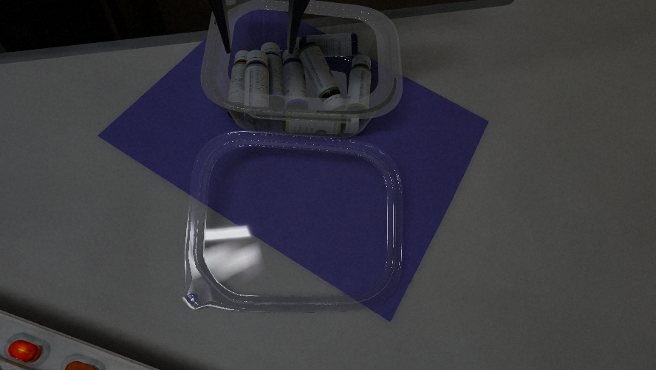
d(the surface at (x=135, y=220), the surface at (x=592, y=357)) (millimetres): 429
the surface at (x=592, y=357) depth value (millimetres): 370
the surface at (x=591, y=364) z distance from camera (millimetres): 367
